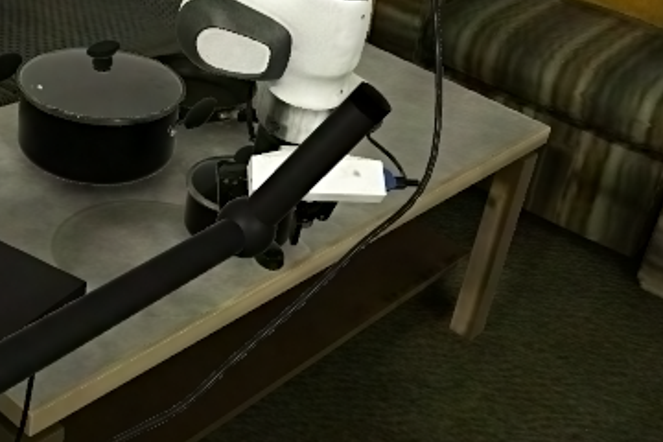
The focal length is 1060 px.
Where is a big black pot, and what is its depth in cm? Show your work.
Location: (129, 162)
Edges: (16, 139), (176, 142)
Apparent size = sqrt((176 - 16)^2 + (142 - 139)^2) = 160 px
Actual size: about 22.0 cm
Distance from the camera = focal length * actual size / apparent size = 1060 * 22.0 / 160 = 145.8 cm
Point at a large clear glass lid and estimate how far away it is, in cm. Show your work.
Location: (127, 76)
Edges: (15, 82), (184, 82)
Apparent size = 184 - 15 = 169 px
Actual size: about 23.5 cm
Distance from the camera = focal length * actual size / apparent size = 1060 * 23.5 / 169 = 147.4 cm
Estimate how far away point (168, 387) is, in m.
1.54
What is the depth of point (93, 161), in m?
1.42
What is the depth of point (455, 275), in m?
2.22
